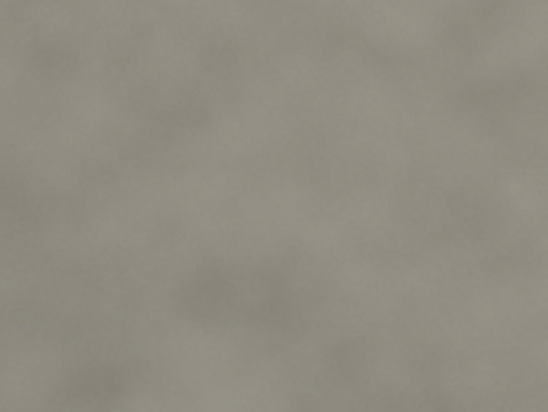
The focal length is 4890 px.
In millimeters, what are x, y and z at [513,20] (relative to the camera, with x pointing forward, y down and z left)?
(1122, -43, -55)

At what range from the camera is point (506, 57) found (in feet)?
3.666

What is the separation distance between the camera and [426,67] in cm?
111.6

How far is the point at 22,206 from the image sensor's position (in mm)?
1100

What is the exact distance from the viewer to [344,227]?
43.22 inches

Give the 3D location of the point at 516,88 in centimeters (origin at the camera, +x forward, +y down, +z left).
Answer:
(111.4, -2.7, -5.5)

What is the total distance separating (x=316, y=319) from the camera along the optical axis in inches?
42.81

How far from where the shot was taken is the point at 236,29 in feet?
3.677

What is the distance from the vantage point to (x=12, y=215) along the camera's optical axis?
3.606 ft

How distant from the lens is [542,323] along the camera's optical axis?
1.087 m

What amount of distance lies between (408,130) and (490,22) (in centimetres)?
3.4

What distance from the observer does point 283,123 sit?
111.0 centimetres

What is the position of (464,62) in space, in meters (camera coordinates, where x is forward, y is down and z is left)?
(1.117, -0.033, -0.044)
